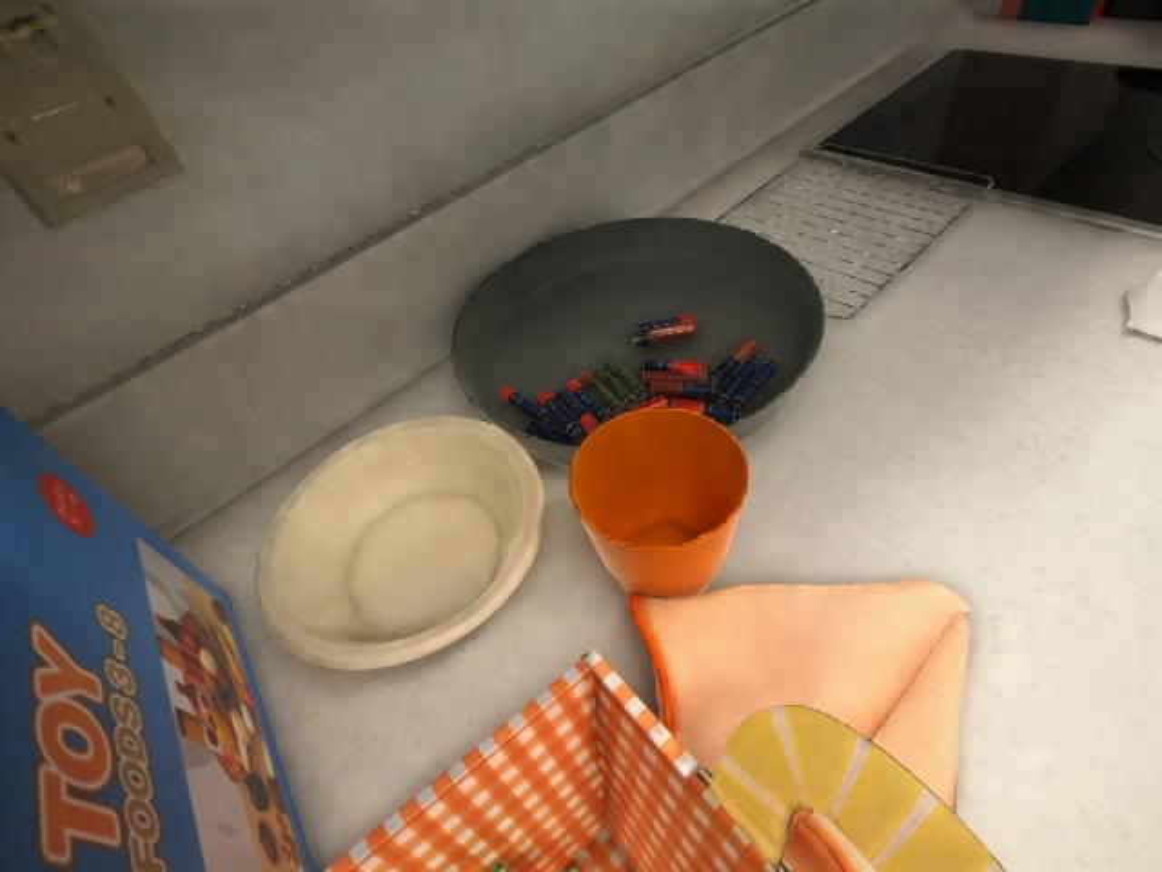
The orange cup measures 7.7 centimeters across.
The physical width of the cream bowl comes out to 15.4 centimeters.
